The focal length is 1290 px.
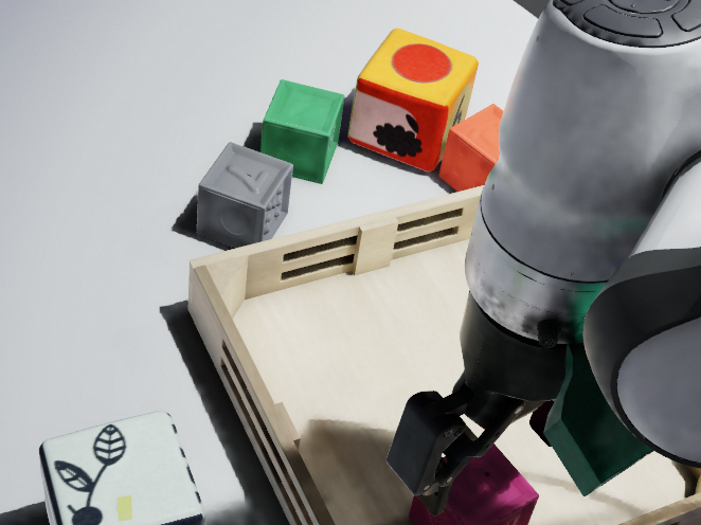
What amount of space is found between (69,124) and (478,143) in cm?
33.2

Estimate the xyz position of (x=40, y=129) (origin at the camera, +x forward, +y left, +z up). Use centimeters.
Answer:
(104.7, 25.0, 10.7)

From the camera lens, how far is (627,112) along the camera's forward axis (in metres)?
0.525

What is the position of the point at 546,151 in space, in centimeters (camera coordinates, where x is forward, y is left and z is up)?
(55.3, -8.5, 4.8)

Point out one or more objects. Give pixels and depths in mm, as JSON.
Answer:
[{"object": "patterned block", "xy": [427, 89], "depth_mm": 1015}, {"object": "patterned cube", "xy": [111, 521], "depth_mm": 727}, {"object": "grey block", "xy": [232, 201], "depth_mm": 954}]

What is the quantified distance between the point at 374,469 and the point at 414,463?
0.167 meters

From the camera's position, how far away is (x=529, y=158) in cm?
56.3

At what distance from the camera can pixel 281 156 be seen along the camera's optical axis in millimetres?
1034

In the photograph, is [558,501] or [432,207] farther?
[432,207]

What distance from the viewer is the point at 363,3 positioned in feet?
3.979

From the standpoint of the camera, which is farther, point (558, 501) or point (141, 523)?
point (558, 501)

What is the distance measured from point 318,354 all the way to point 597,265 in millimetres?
360

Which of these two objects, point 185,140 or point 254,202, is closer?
point 254,202

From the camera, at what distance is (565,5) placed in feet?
1.750

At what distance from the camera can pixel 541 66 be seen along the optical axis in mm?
541

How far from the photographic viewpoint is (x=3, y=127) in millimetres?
1044

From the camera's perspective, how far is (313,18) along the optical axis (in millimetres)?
1188

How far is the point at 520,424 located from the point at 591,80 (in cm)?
41.7
